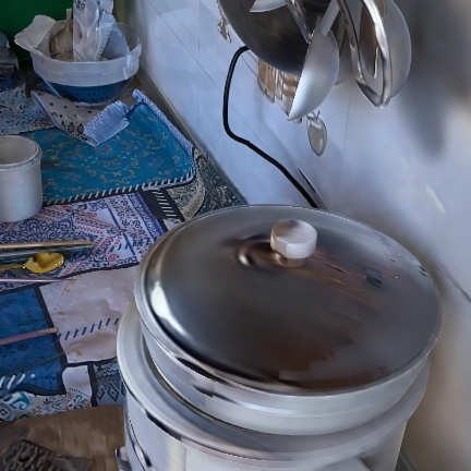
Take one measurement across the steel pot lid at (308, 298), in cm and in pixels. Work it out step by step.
True size ≈ 23.9 cm
Edge pixels: (140, 298), (437, 298)
Apparent size = 437 − 140 = 297 px
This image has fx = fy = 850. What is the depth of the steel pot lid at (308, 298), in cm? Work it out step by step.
Depth = focal length × true size / apparent size = 850 × 23.9 / 297 = 68.4 cm
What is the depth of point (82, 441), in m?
0.87
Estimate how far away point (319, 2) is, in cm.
75.7
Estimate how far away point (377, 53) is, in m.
0.63
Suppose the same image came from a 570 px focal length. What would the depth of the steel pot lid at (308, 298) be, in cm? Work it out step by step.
Depth = focal length × true size / apparent size = 570 × 23.9 / 297 = 45.9 cm
